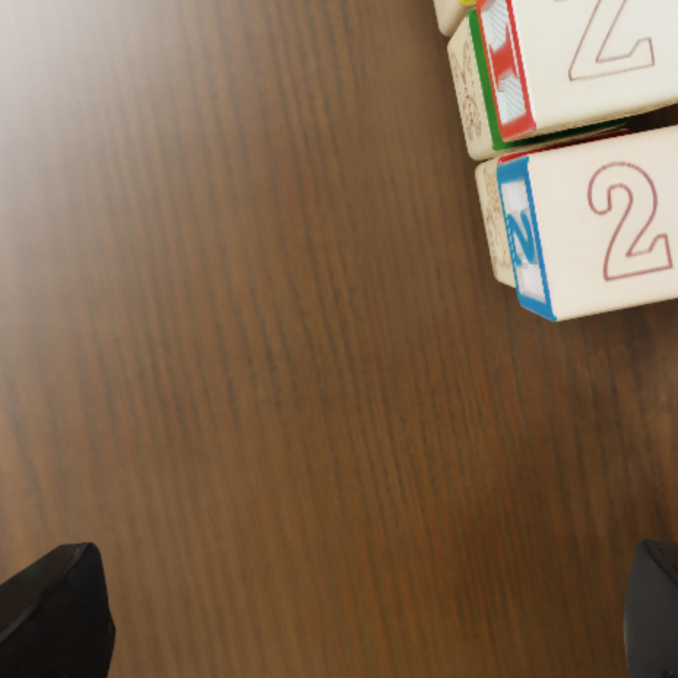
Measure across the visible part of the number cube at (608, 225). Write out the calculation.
Real span: about 3.0 cm
Edges: (592, 142), (624, 308)
Apparent span = sqrt((624 - 592)^2 + (308 - 142)^2) = 169 px
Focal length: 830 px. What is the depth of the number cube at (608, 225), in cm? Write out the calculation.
Distance = focal length * real span / apparent span = 830 * 3.0 / 169 = 14.7 cm
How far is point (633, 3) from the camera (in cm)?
14.1
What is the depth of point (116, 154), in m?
0.20
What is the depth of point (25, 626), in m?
0.07
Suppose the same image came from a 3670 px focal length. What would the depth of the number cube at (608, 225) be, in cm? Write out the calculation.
Distance = focal length * real span / apparent span = 3670 * 3.0 / 169 = 65.1 cm
